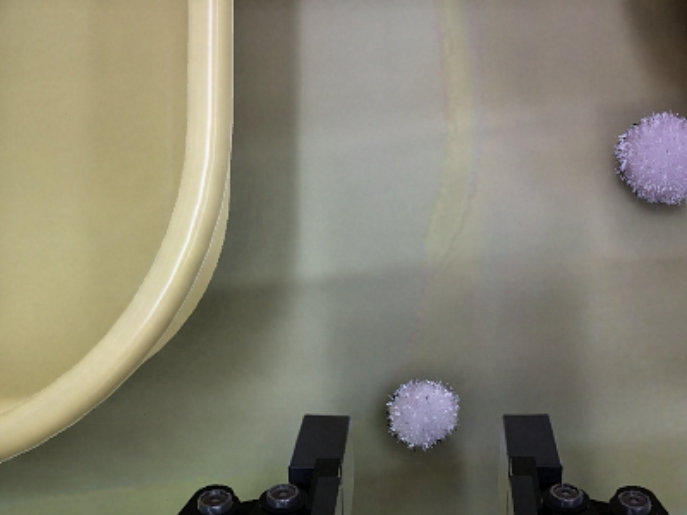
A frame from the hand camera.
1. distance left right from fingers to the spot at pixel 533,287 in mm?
22 millimetres right.
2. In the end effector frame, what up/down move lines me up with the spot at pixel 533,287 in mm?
16 millimetres up.
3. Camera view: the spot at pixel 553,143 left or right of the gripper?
Right.
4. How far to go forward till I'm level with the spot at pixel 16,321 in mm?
31 millimetres.
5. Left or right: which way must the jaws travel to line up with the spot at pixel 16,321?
Left.
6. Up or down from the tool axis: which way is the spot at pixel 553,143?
Up.
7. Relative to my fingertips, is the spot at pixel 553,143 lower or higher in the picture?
Higher.
